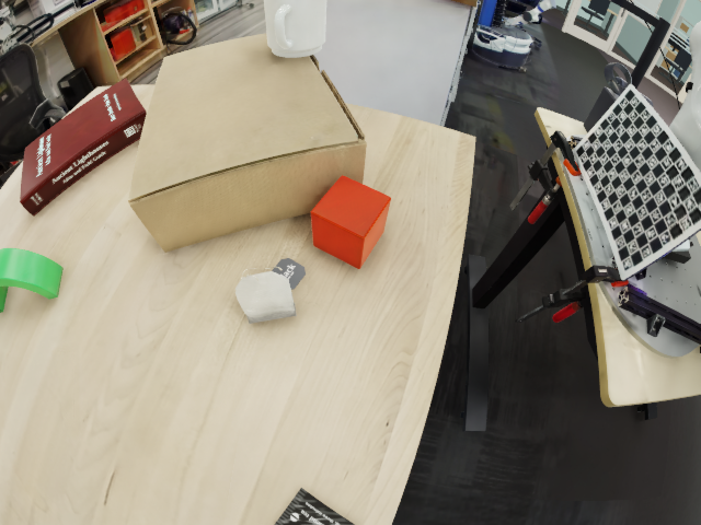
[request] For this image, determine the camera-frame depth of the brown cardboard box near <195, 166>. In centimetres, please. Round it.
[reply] approx. 24 cm
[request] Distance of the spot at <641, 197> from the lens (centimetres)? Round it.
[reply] approx. 35 cm
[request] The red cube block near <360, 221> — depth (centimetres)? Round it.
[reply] approx. 26 cm
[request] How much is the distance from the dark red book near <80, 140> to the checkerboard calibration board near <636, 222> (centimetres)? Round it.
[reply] approx. 86 cm
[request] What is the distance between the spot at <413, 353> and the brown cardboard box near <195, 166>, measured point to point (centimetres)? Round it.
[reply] approx. 24 cm
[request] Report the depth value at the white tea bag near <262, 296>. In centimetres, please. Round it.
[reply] approx. 24 cm
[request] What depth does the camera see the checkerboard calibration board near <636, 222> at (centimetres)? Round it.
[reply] approx. 36 cm
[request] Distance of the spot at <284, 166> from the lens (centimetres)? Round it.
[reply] approx. 26 cm
